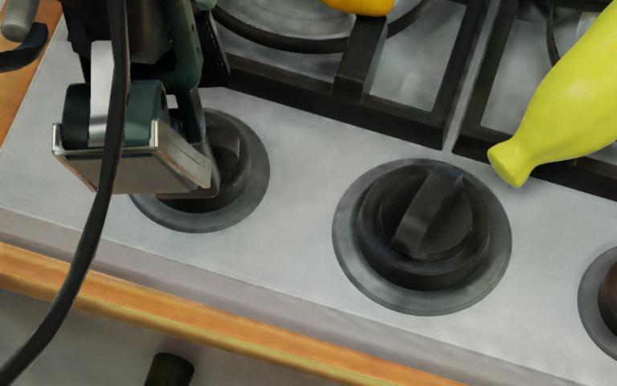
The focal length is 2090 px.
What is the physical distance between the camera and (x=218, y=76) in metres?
0.69

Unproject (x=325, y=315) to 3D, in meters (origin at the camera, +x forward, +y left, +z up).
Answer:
(0.689, -0.006, -0.040)

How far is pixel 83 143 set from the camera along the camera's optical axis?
572mm

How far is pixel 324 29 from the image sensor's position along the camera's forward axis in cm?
74.0

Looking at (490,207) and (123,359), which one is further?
(123,359)

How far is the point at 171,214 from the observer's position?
69.9 cm

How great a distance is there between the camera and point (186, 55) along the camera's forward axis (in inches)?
23.91

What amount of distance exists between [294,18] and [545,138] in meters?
0.11

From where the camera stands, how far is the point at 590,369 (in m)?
0.68

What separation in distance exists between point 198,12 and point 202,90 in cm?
6.7

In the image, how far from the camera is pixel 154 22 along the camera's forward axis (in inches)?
23.11

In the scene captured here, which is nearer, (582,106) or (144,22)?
(144,22)

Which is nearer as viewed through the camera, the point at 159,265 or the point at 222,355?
the point at 159,265

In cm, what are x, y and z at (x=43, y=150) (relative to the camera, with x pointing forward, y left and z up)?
(71.0, 9.0, 1.4)

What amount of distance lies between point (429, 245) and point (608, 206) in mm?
71

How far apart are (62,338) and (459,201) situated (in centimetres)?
16.9

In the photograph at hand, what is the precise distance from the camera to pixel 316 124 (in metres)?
0.72

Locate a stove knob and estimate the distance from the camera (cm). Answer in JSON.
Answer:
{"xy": [442, 219], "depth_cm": 68.6}
